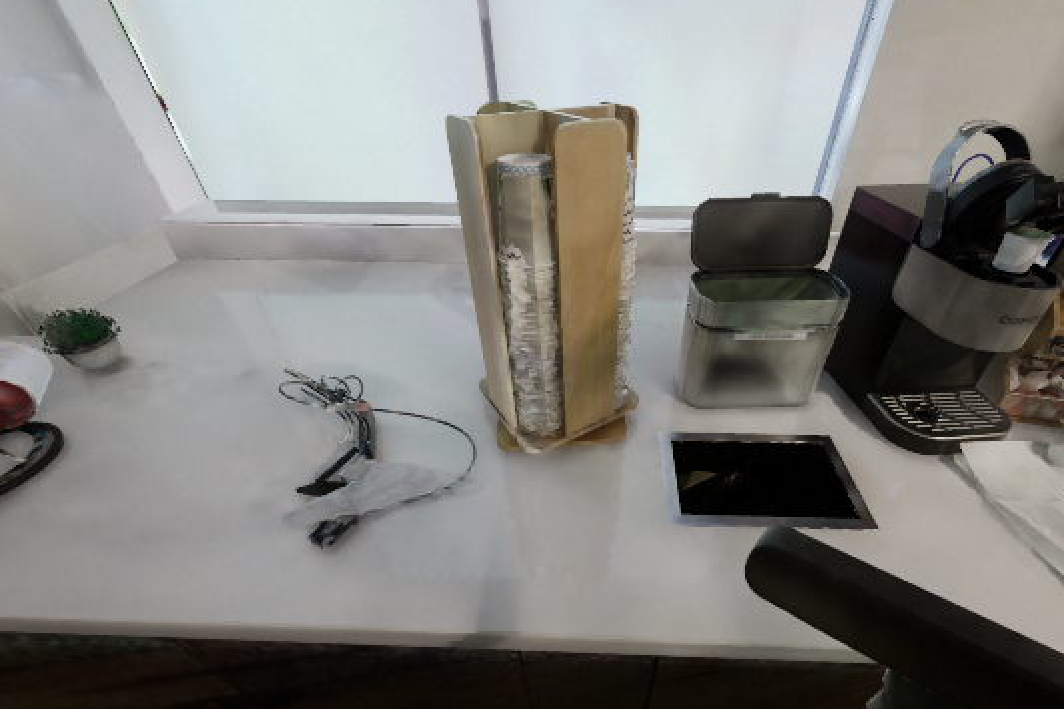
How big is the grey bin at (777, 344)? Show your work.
Physical size ≈ 35.8 cm
Opposite edges: (756, 407), (778, 191)
Apparent size = √((778 − 756)² + (407 − 191)²) = 217 px
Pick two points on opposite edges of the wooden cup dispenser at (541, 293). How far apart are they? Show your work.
Physical size ≈ 46.6 cm
Opposite edges: (541, 107), (541, 453)
Apparent size = 453 − 107 = 346 px
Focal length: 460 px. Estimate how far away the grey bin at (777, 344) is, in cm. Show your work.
Distance = focal length × physical size ÷ apparent size = 460 × 35.8 ÷ 217 = 75.9 cm
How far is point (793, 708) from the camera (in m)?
0.659
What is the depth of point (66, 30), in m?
1.088
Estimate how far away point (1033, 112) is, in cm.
107.6
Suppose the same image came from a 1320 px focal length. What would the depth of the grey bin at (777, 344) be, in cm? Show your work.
Distance = focal length × physical size ÷ apparent size = 1320 × 35.8 ÷ 217 = 217.8 cm
